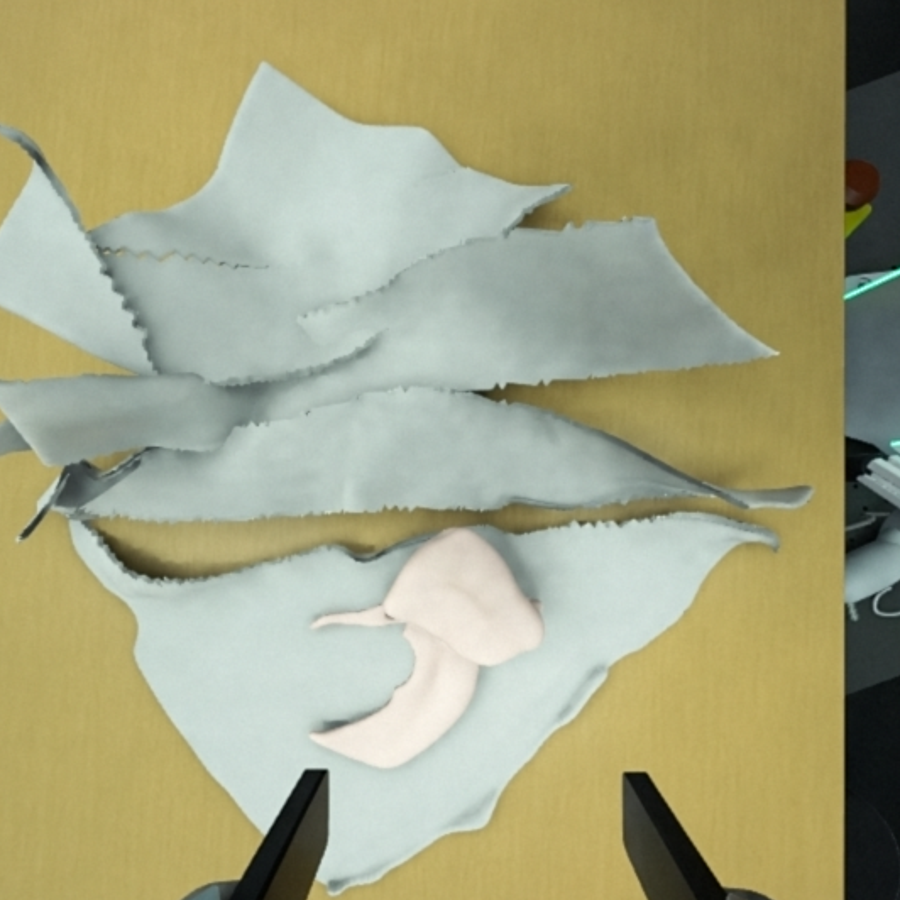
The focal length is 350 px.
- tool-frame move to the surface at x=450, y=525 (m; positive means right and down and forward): [-0.013, -0.064, +0.131]
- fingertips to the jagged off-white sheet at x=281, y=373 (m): 0.227
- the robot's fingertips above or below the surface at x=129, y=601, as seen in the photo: below
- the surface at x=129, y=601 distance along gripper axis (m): 0.126
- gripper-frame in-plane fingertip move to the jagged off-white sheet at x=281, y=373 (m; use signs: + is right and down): [-0.120, -0.164]
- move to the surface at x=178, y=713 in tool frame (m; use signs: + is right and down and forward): [-0.199, +0.063, +0.126]
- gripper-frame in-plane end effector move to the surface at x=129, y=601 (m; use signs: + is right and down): [-0.235, -0.013]
